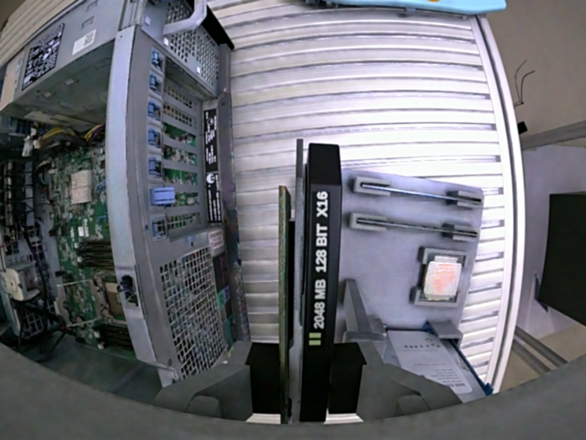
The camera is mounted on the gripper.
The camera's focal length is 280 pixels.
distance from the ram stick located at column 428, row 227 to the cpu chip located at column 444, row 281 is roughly 0.068 metres
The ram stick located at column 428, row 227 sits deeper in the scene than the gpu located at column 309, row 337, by 0.188 metres.
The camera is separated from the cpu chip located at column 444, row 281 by 0.267 metres.
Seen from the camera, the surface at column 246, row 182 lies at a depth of 0.304 metres.
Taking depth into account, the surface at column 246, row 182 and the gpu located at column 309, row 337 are 0.254 metres apart.
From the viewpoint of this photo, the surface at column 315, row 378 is 0.069 metres away.
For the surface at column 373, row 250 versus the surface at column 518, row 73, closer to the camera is the surface at column 373, row 250.
